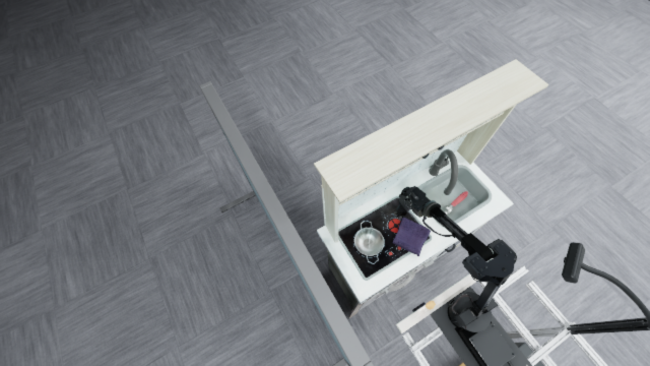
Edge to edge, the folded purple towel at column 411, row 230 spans 9.4 cm.
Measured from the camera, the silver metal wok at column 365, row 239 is 107.0 cm away.
